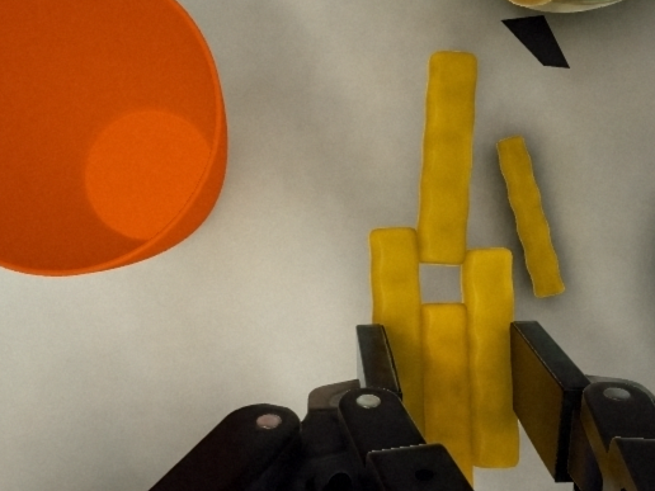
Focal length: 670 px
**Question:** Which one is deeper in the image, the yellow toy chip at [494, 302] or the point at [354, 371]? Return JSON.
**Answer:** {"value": "point at [354, 371]"}

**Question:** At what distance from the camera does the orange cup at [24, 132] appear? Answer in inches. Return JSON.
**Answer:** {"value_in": 8.1}

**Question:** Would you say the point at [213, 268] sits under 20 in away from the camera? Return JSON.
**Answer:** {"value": true}

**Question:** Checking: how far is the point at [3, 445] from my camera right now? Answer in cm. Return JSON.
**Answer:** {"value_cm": 23.2}

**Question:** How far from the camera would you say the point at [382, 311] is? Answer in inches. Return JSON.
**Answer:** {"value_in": 6.6}

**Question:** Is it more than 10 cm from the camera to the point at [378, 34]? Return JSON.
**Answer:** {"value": true}

